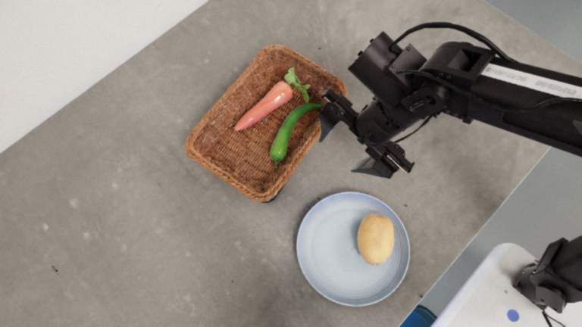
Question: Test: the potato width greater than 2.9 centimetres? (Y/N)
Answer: Y

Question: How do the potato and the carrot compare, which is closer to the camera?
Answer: the potato

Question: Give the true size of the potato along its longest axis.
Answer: ~8.5 centimetres

